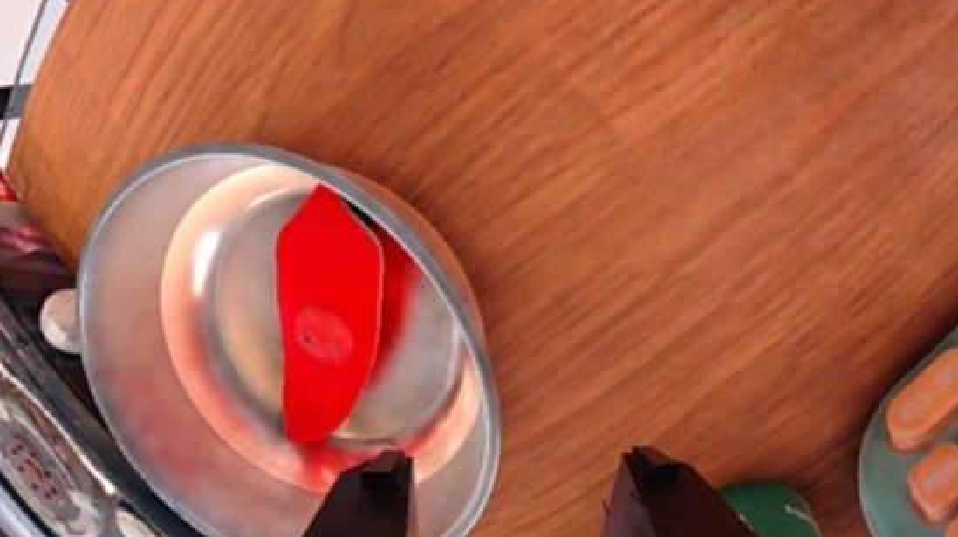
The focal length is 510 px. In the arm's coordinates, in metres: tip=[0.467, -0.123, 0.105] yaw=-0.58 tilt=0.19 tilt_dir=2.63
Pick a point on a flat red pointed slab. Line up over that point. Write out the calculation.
Flat red pointed slab: pixel (314, 271)
Going straight down, the gripper lands at: (540, 345)
Error right in the image ≈ -0.057 m
Error up in the image ≈ 0.025 m
Image right, in the arm's axes = (cos(yaw), sin(yaw)) = (cos(-0.58), sin(-0.58)) = (0.836, -0.548)
Image up, in the arm's axes = (-sin(yaw), cos(yaw)) = (0.548, 0.836)
Move = error right · image right + error up · image up = -0.057 · (0.836, -0.548) + 0.025 · (0.548, 0.836) = (-0.034, 0.052) m
Goal = tip + move = (0.467, -0.123) + (-0.034, 0.052) = (0.433, -0.071) m
Length of the move = √((-0.034)² + 0.052²) = 0.062 m
Lined up before the move (within 0.02 m)? 0.062 ≥ 0.02, so no
